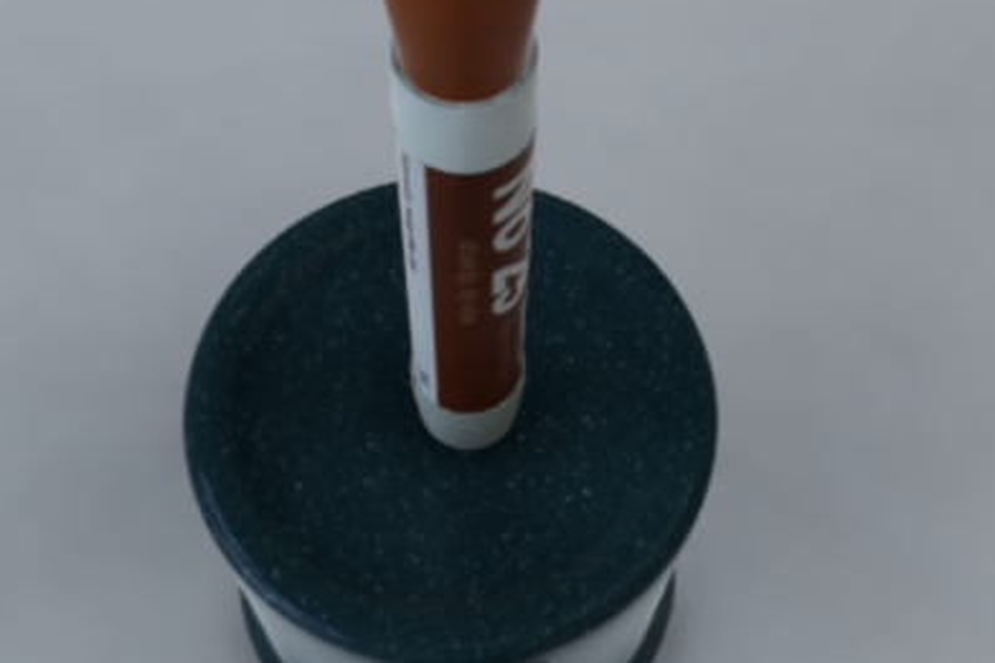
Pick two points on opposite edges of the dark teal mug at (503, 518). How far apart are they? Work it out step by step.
Physical size ≈ 9.8 cm
Endpoints: (244, 620), (717, 434)
Apparent size = √((717 − 244)² + (620 − 434)²) = 508 px
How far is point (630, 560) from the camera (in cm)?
24.0
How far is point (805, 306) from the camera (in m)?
0.364
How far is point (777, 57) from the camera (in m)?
0.391
